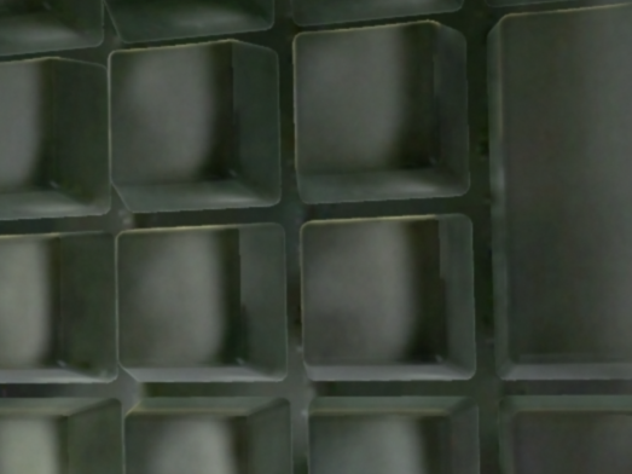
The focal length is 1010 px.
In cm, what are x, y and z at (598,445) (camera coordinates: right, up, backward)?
(2.6, -1.9, -9.5)

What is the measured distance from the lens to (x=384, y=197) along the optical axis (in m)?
0.106

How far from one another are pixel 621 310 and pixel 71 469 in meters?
0.059

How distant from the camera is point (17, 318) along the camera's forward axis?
108mm

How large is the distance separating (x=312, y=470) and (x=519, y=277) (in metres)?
0.028

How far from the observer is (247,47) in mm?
104

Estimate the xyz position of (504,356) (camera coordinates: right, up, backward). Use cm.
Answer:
(1.8, -1.1, -9.7)

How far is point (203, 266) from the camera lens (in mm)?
103

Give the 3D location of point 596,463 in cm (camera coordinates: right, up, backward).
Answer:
(2.6, -2.1, -9.5)

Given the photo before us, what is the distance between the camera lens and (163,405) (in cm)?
10.9

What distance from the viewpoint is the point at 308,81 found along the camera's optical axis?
100 millimetres

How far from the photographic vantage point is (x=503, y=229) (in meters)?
0.097

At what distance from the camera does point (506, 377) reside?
102 millimetres

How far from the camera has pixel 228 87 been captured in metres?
0.102

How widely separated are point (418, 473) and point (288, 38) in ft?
0.158
